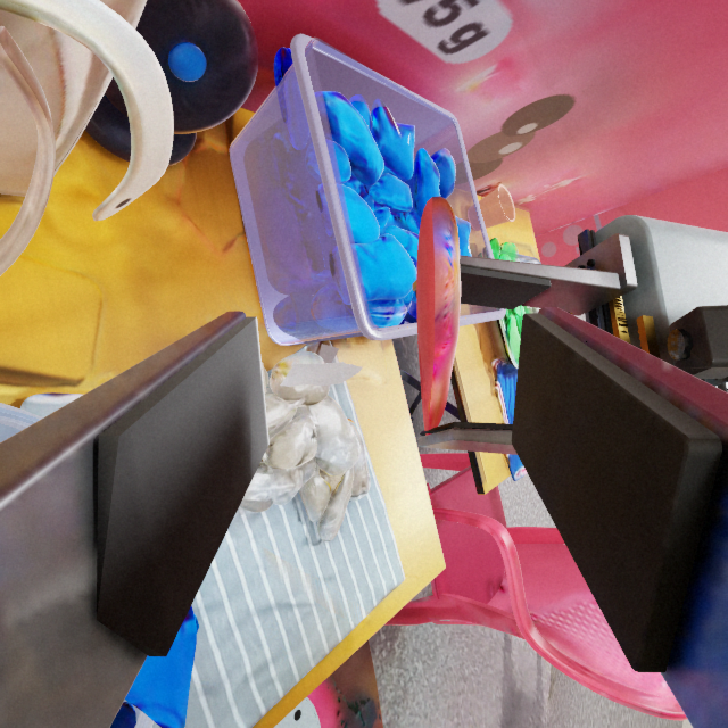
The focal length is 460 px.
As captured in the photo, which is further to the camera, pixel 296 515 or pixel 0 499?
pixel 296 515

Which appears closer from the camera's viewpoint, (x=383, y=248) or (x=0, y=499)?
(x=0, y=499)

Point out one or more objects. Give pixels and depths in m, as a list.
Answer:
- small bag (341, 501): 0.476 m
- red pouch (444, 292): 0.139 m
- clear plastic bin (307, 274): 0.416 m

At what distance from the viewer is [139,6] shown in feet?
0.67

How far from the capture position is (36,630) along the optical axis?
3.6cm

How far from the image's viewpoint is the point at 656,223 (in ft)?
0.72

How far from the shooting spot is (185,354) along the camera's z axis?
2.57 inches

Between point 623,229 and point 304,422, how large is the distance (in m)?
0.29

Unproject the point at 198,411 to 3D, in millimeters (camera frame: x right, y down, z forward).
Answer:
(-22, 6, 62)

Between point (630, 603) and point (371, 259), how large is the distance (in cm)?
38.2

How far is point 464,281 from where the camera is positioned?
0.19 metres

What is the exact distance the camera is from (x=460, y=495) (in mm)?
1136

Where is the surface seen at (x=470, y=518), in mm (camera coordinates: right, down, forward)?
(205, 297, 893)

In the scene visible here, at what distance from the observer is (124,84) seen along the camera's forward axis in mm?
165

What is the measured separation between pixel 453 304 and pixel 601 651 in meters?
1.10

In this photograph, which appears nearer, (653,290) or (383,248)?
(653,290)

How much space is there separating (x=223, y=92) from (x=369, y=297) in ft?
0.69

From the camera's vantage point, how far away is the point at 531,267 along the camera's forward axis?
7.74 inches
